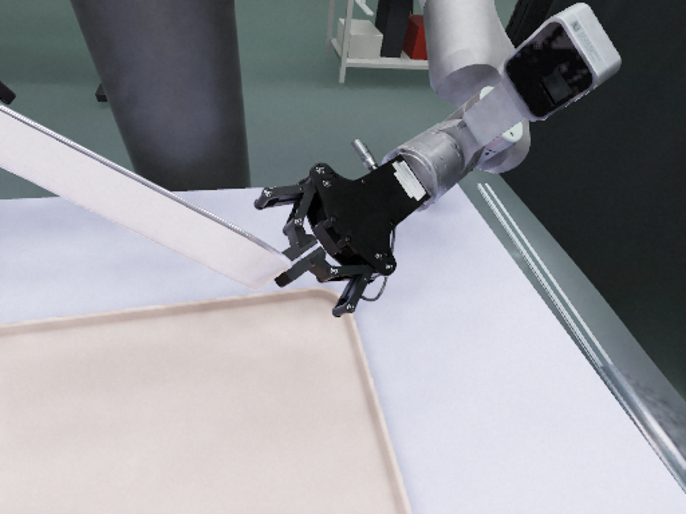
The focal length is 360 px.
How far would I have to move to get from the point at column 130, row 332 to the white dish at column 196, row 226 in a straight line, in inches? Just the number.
9.2
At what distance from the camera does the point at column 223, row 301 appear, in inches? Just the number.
13.1
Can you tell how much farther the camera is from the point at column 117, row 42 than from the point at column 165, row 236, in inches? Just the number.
8.9
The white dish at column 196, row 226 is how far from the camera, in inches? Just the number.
5.4
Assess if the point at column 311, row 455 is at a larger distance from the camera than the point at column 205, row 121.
Nope
